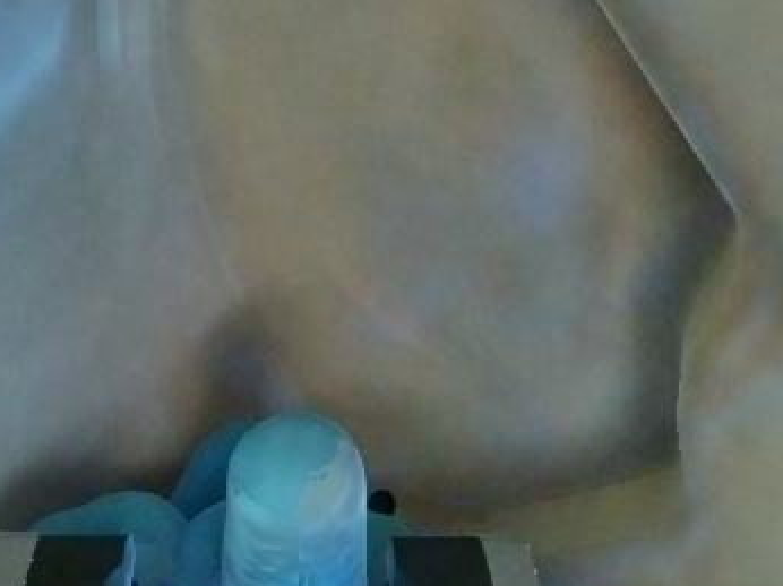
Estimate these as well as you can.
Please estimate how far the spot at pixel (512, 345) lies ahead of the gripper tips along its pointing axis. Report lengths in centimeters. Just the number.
2
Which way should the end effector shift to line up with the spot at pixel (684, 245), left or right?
right
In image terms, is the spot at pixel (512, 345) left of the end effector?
no
